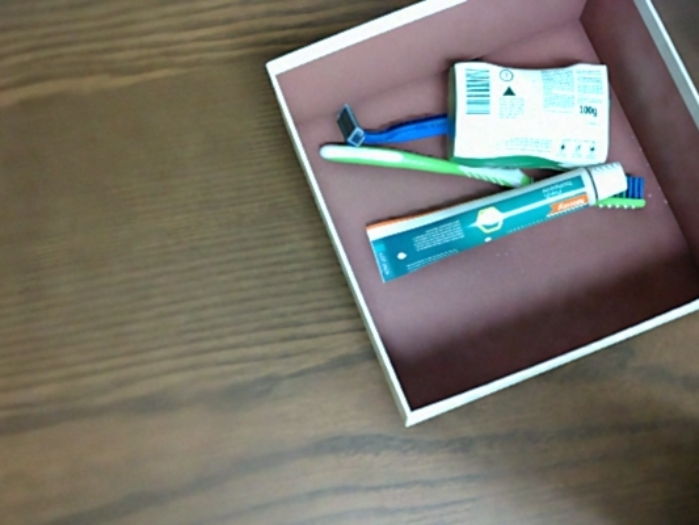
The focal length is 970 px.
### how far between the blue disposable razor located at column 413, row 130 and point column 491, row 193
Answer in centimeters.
5.8 cm

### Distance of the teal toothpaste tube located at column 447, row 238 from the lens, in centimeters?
53.4 cm

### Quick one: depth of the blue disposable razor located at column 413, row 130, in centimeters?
55.2 cm

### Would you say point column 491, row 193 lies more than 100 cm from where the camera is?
no

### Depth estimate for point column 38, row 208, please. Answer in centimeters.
57.0 cm

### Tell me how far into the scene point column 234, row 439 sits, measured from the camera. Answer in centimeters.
53.5 cm

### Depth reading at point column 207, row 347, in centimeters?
54.7 cm

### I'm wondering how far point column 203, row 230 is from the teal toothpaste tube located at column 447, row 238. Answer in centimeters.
14.1 cm

